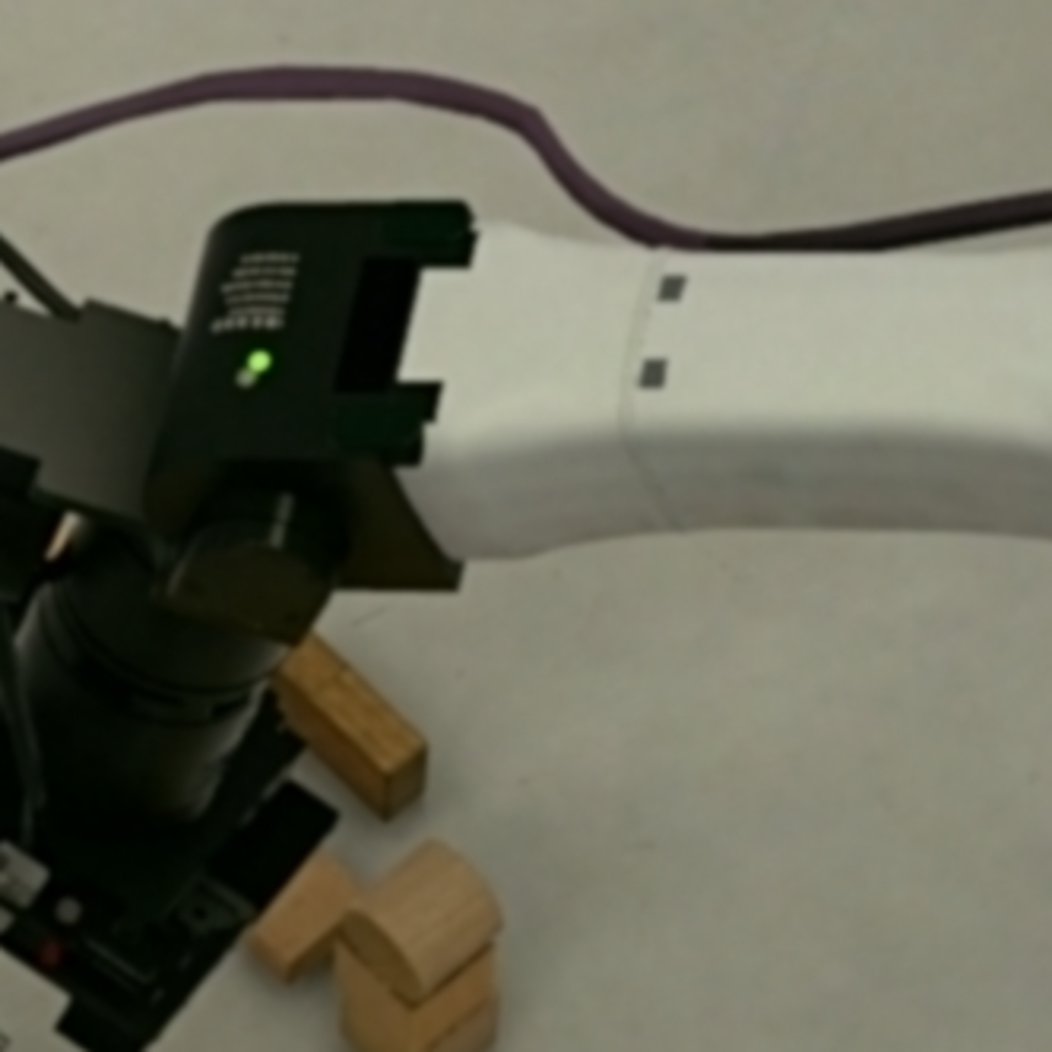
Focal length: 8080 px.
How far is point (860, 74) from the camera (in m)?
2.27
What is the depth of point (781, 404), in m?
1.71
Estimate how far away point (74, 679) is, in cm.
185.3
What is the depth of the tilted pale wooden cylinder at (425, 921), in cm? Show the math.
Actual span ≈ 3.0 cm
Endpoints: (385, 874), (462, 964)
Span in the image = √((462 - 385)² + (964 - 874)²) = 118 px
Depth = focal length · actual span / span in the image = 8080 · 3.0 / 118 = 205.4 cm
